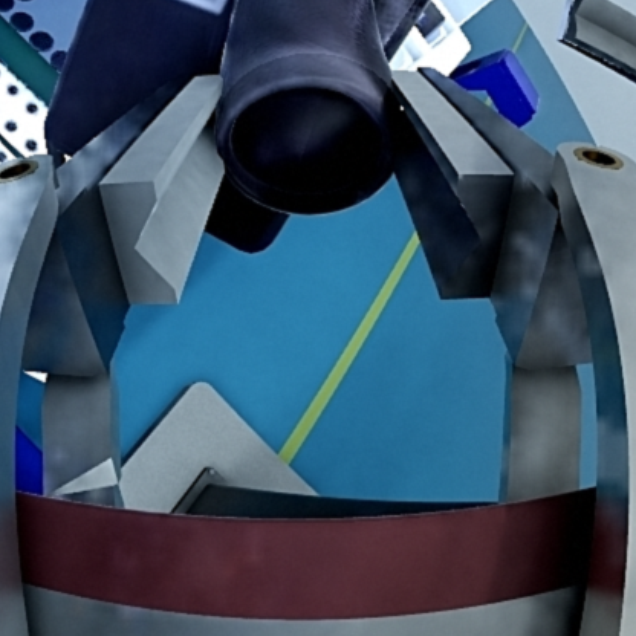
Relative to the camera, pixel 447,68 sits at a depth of 51 centimeters.
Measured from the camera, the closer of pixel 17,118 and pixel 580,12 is pixel 580,12.
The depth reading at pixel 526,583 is 2 centimeters.
